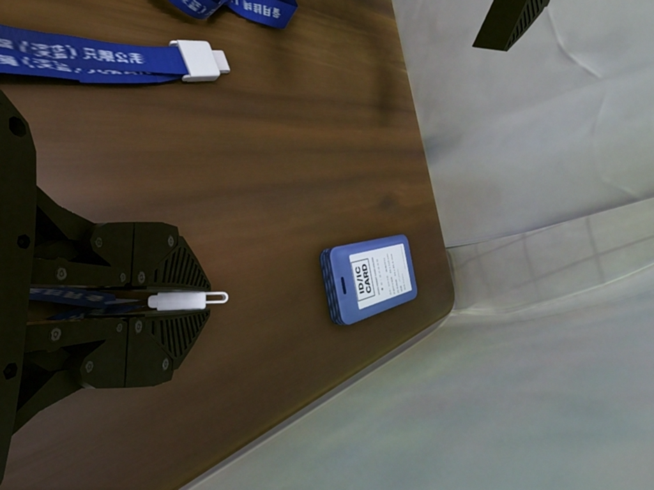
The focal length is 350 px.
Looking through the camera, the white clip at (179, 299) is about 19 cm away.
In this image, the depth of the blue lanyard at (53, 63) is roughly 20 cm.
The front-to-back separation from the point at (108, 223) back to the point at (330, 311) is 19 cm.
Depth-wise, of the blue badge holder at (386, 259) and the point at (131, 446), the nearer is the point at (131, 446).
